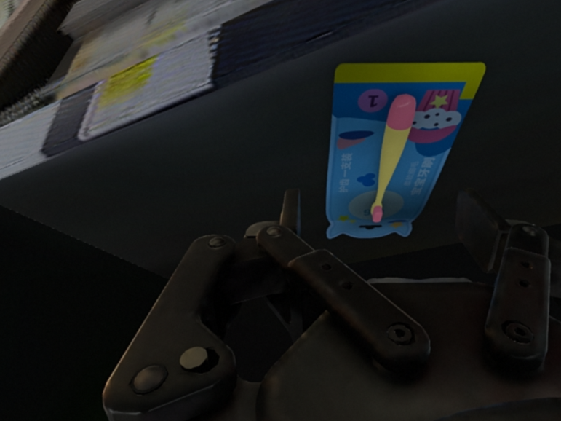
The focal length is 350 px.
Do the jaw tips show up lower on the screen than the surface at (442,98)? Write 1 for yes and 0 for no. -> 1.
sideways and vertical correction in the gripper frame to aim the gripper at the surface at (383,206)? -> To center the surface at (383,206) on the tool axis, the gripper moves 1.2 inches right and 2.5 inches down.
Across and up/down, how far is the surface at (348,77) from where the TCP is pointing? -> Move 0.4 inches left and 2.0 inches up to align with the surface at (348,77).
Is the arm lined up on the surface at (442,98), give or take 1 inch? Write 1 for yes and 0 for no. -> 0
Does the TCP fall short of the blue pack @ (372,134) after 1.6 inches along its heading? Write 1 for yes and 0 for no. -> 1
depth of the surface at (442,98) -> It's 8.1 inches away.
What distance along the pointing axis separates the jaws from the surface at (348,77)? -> 1.8 inches in the pointing direction.
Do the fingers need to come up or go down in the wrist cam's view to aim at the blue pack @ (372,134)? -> Shift up, then it points at the blue pack @ (372,134).
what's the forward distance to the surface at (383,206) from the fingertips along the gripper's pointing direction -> Still 4.6 inches.
